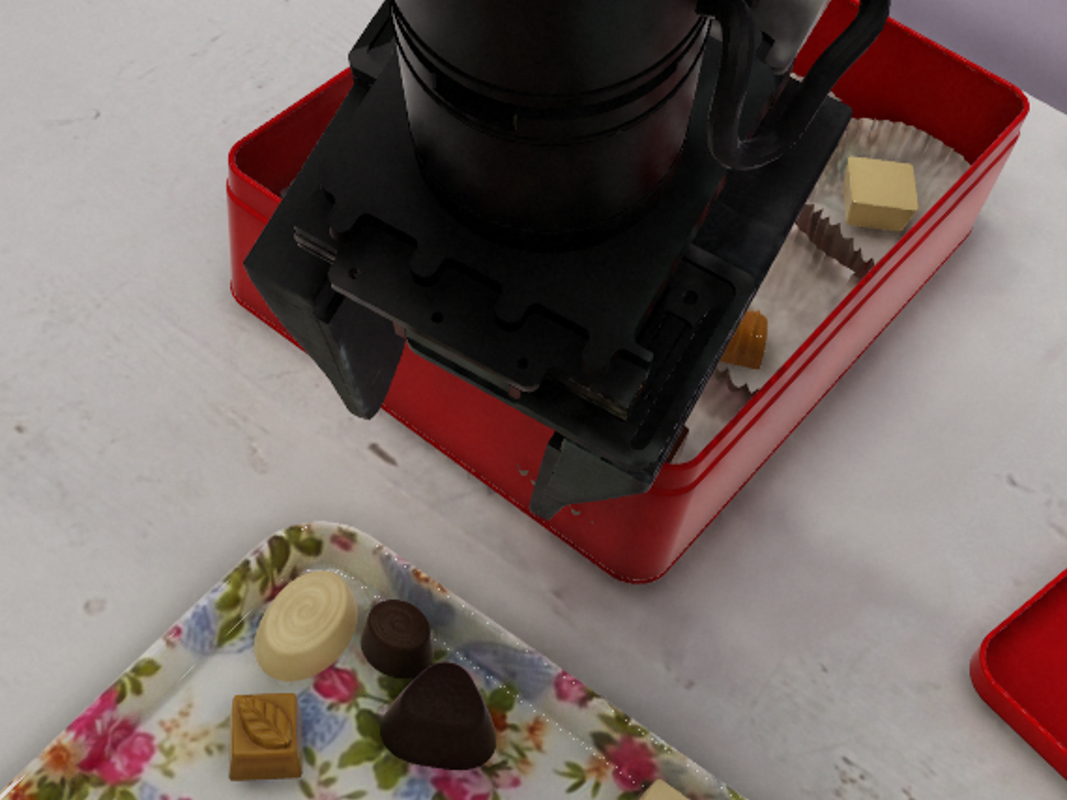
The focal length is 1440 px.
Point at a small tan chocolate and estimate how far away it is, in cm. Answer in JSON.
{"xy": [261, 722], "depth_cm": 41.7}
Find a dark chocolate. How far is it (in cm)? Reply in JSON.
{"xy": [420, 731], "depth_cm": 42.3}
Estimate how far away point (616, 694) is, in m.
0.460
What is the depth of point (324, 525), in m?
0.463
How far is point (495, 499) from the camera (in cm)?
49.9
